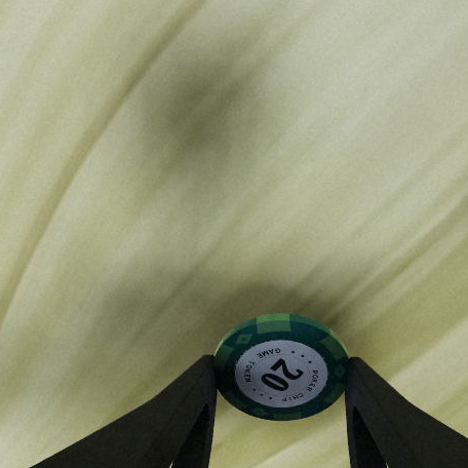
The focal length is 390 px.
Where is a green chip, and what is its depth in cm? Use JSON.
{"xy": [274, 364], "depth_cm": 10.7}
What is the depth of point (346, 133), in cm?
10.8
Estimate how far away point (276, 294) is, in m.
0.133
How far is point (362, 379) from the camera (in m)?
0.090
